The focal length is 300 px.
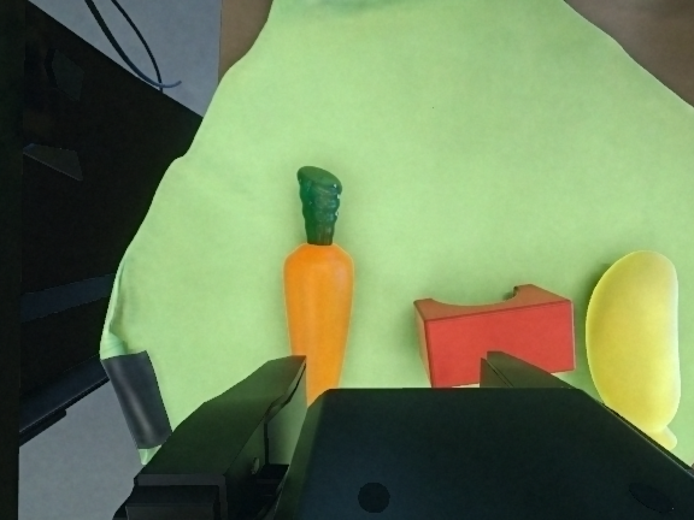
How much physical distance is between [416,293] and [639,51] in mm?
146

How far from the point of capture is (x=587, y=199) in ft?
0.43

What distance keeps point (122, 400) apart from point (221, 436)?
0.440 ft

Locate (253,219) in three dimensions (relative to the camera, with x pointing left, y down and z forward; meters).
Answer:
(0.043, -0.019, 0.143)

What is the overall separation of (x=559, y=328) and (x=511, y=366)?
0.166ft

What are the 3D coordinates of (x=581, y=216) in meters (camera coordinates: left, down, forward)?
(-0.111, -0.021, 0.133)

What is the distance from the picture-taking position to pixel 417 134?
0.435 ft

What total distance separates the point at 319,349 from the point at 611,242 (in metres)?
0.14

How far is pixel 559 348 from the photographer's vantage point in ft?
0.37

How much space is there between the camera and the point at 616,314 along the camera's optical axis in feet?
0.39

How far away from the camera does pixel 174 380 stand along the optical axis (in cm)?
15.4

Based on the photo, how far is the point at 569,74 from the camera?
0.12m

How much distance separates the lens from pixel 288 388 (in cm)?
7.2

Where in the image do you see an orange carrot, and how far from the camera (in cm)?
(317, 263), 11.6 cm

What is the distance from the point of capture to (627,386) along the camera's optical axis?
11.9 cm

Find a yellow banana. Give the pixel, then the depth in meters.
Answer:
(630, 301), 0.115 meters

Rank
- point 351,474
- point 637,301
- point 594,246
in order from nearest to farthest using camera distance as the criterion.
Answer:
point 351,474 → point 637,301 → point 594,246

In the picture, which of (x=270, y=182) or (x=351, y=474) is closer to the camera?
(x=351, y=474)

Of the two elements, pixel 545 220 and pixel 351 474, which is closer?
pixel 351 474
